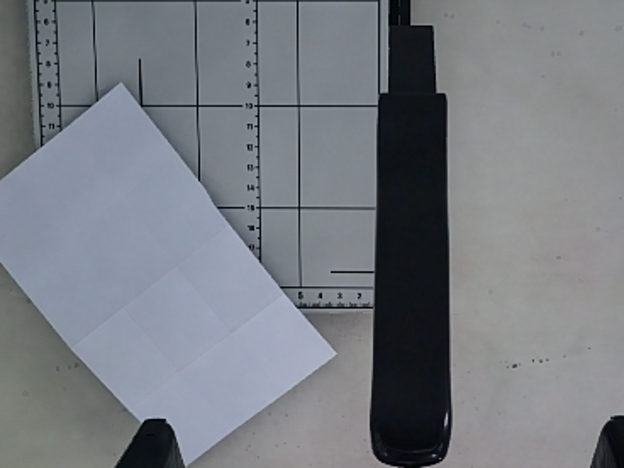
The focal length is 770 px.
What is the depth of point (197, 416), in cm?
40.8
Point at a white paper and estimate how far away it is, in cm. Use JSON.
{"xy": [104, 194], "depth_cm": 38.4}
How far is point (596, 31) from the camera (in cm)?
40.5
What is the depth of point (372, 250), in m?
0.388
